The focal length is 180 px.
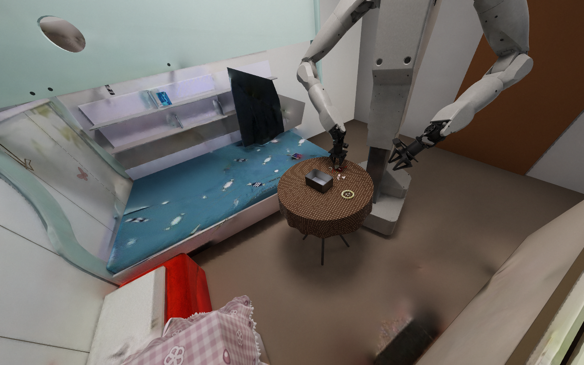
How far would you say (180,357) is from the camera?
1.531 feet

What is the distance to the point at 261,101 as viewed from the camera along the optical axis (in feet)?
6.21

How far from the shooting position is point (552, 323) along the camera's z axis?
0.48 meters

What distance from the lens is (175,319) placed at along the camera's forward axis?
80.7 cm

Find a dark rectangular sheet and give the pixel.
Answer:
(248,103)

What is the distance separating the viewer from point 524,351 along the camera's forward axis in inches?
17.40

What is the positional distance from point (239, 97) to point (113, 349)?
1.96 m

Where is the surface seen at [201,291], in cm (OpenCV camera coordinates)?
(-64.6, 78.0, 125.4)

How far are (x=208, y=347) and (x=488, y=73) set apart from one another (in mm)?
1488

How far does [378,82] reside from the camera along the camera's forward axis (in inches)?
37.52

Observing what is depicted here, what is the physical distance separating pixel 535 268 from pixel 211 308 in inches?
70.34

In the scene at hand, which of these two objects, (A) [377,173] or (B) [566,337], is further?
(A) [377,173]

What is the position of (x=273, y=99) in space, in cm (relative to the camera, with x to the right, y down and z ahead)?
(-21.0, -92.5, 194.5)

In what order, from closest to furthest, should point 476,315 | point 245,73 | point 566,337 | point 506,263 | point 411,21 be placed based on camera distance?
1. point 566,337
2. point 411,21
3. point 476,315
4. point 506,263
5. point 245,73

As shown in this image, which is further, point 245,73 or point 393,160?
point 245,73

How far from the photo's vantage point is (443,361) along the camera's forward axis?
693 mm

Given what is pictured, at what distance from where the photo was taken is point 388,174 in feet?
4.83

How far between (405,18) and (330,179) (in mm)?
774

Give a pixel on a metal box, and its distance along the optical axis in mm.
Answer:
(320, 181), 1118 mm
